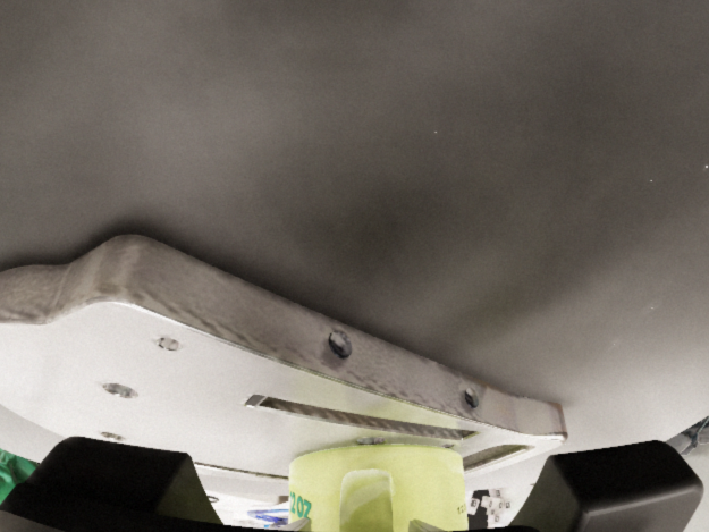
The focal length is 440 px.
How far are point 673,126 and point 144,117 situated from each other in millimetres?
113

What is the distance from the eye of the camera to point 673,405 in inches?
9.50

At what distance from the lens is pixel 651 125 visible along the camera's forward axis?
0.08 metres

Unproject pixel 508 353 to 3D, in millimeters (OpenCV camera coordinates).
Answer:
(58, 33, 158)

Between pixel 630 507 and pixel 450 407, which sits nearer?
pixel 630 507

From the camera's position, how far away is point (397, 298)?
0.417 ft

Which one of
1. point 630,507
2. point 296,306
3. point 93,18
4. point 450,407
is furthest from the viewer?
point 450,407

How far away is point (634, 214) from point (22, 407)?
0.809 ft

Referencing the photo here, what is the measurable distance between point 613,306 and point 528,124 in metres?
0.09

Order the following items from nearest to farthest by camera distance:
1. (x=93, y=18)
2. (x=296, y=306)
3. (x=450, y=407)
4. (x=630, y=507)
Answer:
(x=630, y=507) < (x=93, y=18) < (x=296, y=306) < (x=450, y=407)

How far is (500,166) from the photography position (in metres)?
0.09

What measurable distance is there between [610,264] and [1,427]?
0.42m

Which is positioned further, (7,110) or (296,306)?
(296,306)

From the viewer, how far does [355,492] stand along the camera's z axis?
12.9cm

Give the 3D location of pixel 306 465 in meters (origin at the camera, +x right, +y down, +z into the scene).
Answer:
(-0.021, 0.086, 0.177)

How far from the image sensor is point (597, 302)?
0.435 feet

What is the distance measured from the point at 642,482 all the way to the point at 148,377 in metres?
0.13

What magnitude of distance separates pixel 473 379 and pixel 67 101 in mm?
166

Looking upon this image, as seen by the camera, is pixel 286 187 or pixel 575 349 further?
pixel 575 349

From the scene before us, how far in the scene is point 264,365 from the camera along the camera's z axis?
114mm

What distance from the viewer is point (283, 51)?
0.226 ft

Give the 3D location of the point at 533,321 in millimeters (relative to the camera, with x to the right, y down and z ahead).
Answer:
(61, 18, 140)

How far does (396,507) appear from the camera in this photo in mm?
154
